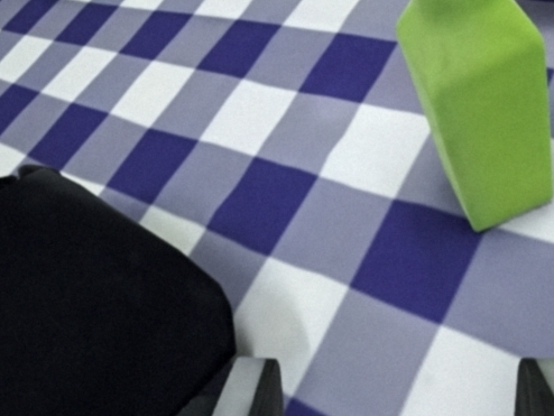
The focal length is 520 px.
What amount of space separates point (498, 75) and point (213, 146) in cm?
17.9

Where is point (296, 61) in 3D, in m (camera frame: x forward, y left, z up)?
(0.286, -0.012, 0.082)

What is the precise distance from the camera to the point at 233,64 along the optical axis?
1.015 ft

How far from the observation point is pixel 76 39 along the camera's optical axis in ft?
1.338

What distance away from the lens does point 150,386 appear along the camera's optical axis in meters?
0.162

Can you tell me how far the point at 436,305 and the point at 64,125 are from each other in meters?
0.270

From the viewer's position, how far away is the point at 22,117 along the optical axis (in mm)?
381

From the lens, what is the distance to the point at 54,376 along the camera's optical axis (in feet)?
0.518

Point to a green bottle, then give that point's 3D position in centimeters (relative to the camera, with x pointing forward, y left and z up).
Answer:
[451,19], at (11.7, -4.2, 4.5)

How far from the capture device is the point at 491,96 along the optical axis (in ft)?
0.429

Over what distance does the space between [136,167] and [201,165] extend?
43 millimetres

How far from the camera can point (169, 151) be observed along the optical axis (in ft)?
0.965

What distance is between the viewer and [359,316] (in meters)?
0.195

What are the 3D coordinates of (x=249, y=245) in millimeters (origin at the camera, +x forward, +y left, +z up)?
(237, 10, -16)
